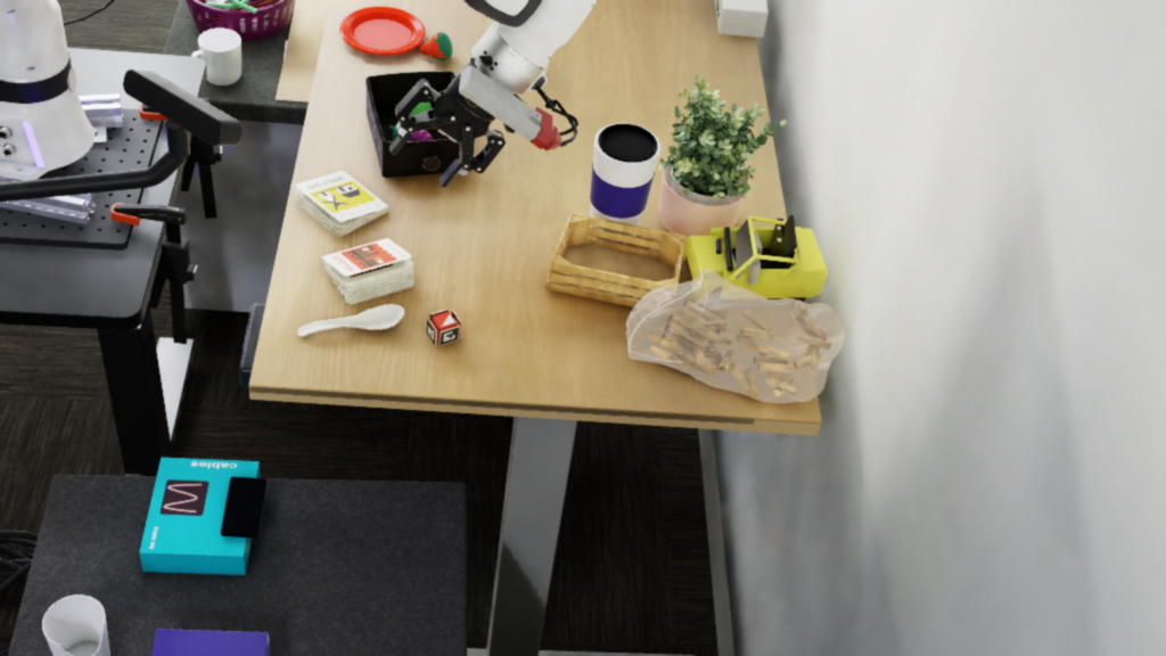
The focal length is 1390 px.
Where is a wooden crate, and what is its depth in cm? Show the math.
Location: (613, 279)
Opposite edges: (554, 250), (679, 275)
Span in pixels = sqrt((679 - 554)**2 + (275 - 250)**2) = 127 px
Real span ~ 17.5 cm
Distance = focal length * real span / span in pixels = 1390 * 17.5 / 127 = 191.5 cm
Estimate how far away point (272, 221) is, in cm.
265.2
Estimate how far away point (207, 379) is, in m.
2.736
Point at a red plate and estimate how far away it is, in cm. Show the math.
Location: (394, 31)
Opposite edges: (339, 31), (425, 31)
Span in pixels = 425 - 339 = 86 px
Real span ~ 14.0 cm
Distance = focal length * real span / span in pixels = 1390 * 14.0 / 86 = 226.3 cm
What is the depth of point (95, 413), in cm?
264.5
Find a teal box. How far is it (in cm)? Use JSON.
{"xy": [189, 548], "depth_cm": 174.2}
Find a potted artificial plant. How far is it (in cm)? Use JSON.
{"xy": [709, 147], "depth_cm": 189.0}
